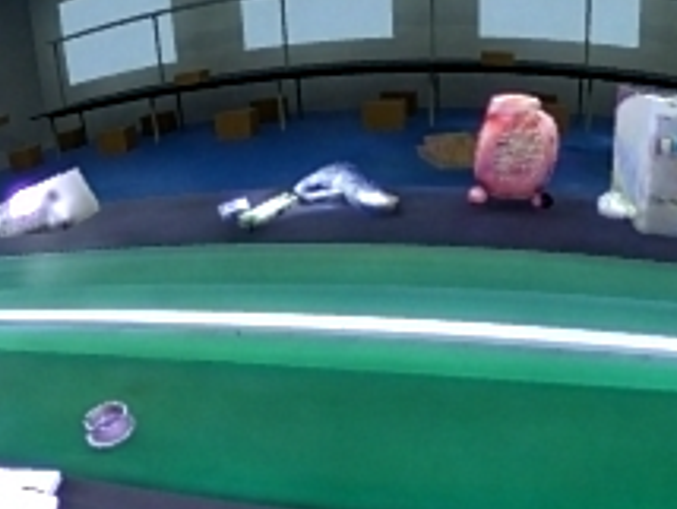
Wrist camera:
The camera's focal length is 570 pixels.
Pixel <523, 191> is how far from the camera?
112.7 centimetres

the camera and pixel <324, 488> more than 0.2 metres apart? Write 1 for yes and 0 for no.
1

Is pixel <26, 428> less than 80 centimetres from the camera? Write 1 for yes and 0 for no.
1

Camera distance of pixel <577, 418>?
52.0 centimetres

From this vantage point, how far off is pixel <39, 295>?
97.5 centimetres

